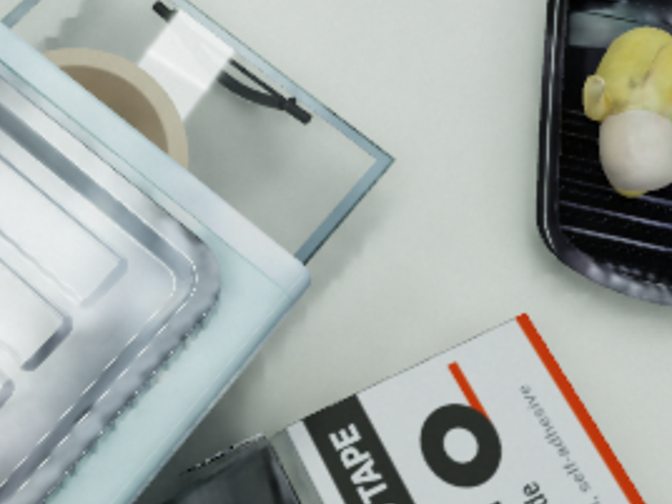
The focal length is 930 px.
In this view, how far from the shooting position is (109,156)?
39.3cm

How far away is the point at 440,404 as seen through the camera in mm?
546

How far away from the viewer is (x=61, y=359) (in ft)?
1.20

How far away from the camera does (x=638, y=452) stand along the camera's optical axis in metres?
0.63

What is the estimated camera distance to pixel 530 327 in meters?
0.57

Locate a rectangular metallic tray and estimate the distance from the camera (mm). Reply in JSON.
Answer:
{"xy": [16, 302], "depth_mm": 368}

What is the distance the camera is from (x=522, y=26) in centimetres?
70.6

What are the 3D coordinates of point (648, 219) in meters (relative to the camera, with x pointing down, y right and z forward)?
(-0.025, 0.196, 0.675)

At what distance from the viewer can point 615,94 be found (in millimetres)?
654

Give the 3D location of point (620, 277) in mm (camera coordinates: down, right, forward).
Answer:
(12, 165, 625)

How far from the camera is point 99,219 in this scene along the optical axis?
38.8 centimetres
